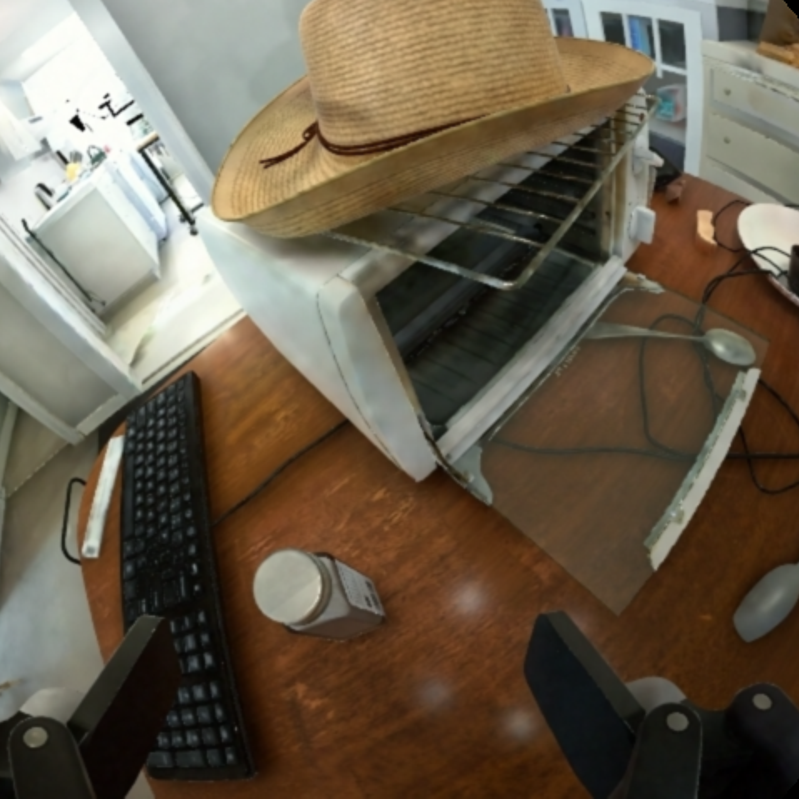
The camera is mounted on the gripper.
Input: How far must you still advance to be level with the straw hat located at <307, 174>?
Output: about 16.8 centimetres
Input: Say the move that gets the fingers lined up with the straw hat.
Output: left by 2.5 centimetres, up by 18.1 centimetres
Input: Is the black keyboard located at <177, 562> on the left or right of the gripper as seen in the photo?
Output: left
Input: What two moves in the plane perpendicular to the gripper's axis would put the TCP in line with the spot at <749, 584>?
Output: right by 28.8 centimetres, down by 8.4 centimetres
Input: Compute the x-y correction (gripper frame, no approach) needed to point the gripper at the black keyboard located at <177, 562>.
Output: left by 15.5 centimetres, down by 12.6 centimetres
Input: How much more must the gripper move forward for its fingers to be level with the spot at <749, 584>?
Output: about 6.2 centimetres
